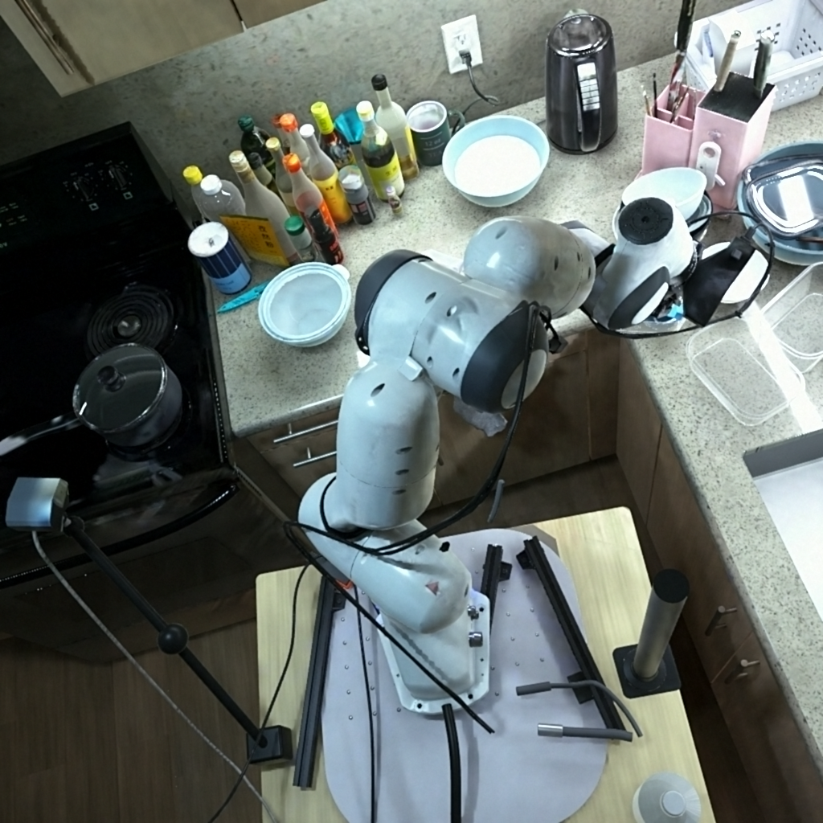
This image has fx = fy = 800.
<question>0.081 m: is the glass lid at <101, 386> wider than that?</question>
<answer>yep</answer>
